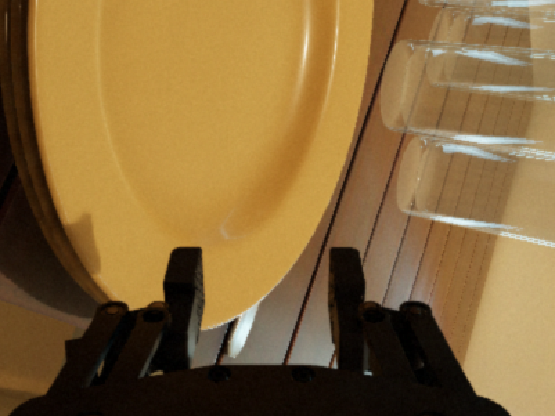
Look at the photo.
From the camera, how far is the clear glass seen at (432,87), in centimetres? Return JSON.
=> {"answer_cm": 46.6}
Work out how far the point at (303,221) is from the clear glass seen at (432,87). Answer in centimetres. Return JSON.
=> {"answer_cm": 18.3}
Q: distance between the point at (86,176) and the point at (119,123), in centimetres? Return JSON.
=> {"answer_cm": 3.7}
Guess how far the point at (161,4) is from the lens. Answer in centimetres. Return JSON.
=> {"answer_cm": 23.5}
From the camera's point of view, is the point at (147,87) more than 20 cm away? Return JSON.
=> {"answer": true}
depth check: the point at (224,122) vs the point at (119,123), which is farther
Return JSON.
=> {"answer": "point at (224,122)"}
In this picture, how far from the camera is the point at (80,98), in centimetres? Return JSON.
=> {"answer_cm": 19.0}
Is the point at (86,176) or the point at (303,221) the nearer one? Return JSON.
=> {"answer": "point at (86,176)"}
